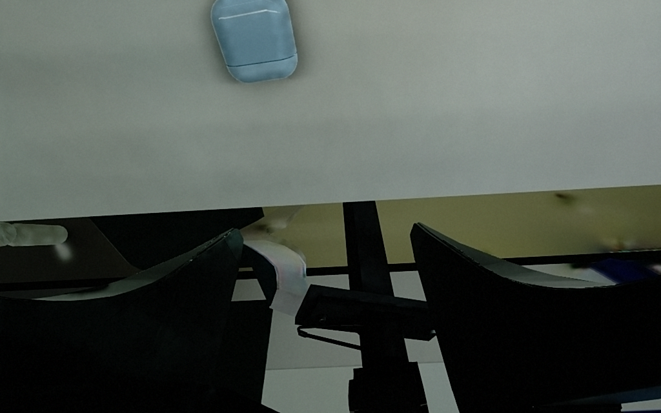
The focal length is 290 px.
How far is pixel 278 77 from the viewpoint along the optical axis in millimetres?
188

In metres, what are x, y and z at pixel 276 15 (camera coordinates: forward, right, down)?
(0.164, -0.030, -0.106)

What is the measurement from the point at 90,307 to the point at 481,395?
106mm

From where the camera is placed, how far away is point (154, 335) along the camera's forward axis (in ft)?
0.267

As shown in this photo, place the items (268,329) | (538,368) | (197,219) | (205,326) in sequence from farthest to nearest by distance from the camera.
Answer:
(268,329) > (197,219) > (205,326) > (538,368)

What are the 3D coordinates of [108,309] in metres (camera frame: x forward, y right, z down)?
(0.066, -0.049, 0.023)

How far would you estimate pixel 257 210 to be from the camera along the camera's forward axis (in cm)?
73.0

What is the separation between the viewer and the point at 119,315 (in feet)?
0.225

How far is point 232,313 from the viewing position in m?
0.805

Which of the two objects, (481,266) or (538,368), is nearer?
(538,368)

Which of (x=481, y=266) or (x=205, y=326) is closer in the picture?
(x=481, y=266)

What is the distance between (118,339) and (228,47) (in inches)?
6.42

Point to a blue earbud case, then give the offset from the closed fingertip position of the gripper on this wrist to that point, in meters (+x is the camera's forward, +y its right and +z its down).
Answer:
(250,57), offset (0.033, -0.045, -0.097)

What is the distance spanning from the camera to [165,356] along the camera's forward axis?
0.283ft

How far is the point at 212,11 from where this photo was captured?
165 millimetres

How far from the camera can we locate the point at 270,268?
482mm

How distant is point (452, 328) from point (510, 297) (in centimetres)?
4.2
